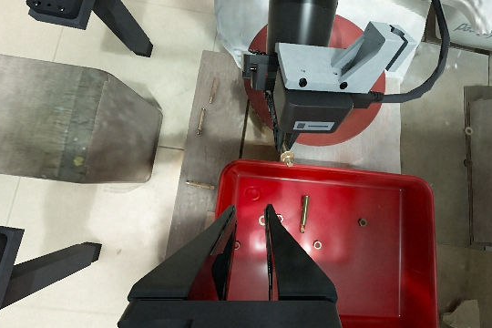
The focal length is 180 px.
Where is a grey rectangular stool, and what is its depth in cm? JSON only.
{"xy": [87, 110], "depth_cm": 29.5}
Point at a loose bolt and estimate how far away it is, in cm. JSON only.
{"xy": [303, 224], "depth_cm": 28.6}
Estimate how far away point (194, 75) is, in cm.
50.2
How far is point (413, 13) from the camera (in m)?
0.34
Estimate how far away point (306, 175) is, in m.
0.29
